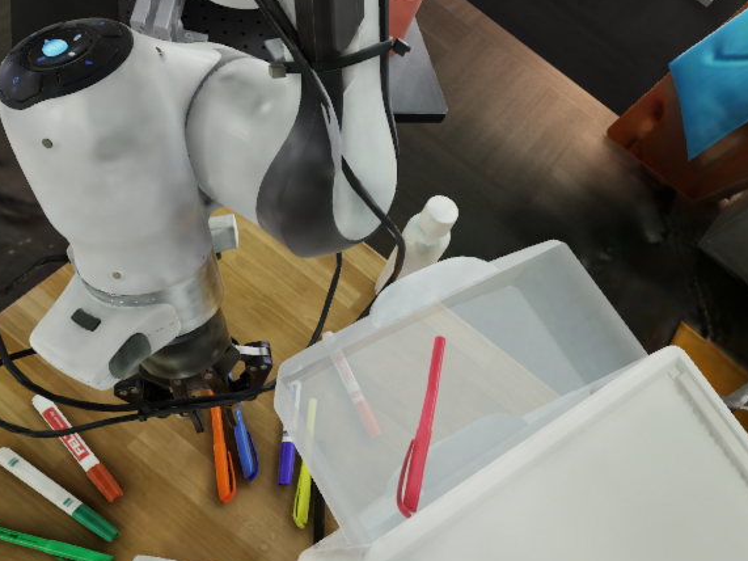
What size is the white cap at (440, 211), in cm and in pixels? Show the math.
True span ≈ 4.1 cm
Endpoints: (427, 234), (449, 198)
Apparent span = √((449 - 427)² + (234 - 198)²) = 42 px
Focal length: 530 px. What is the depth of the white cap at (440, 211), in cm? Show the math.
Depth = focal length × true span / apparent span = 530 × 4.1 / 42 = 51.7 cm
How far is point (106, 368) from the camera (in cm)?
33.2
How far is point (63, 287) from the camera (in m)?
0.58
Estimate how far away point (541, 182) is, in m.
1.92
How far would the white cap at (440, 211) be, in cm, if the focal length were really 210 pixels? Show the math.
Depth = focal length × true span / apparent span = 210 × 4.1 / 42 = 20.5 cm
